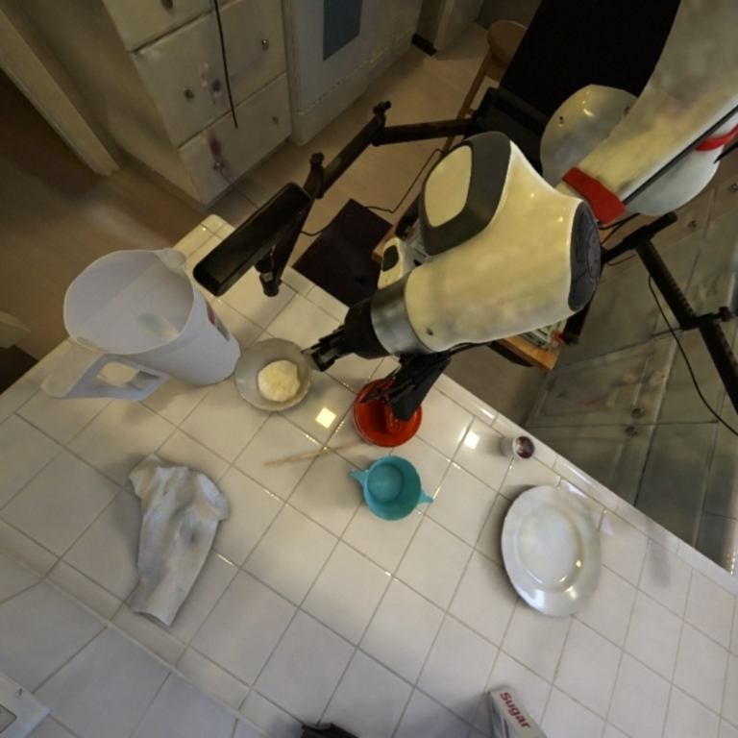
What is the depth value of the coffee pod @ column 516, row 445? Give it in cm.
51.1
How far back is the white plate @ column 547, row 521 relative to the white napkin @ column 184, row 495, as seen by the camera? Give it in cm.
11.2
Distance from camera to the white translucent plastic container @ column 172, row 297: does it exceed 60 cm? True or false?
false
Distance of pixel column 357, row 317 from camera < 20 cm? True or false?
false
What is the depth value of the cabinet door @ column 601, row 392? Give it in cm.
117.8
How far back from the lens is pixel column 150, row 640? Give it in cm.
38.6
Relative to pixel column 704, row 277, how far back does pixel column 285, row 175 sit? Give it in cm.
70.2
Camera distance of pixel column 393, row 578? Give it in cm.
46.0
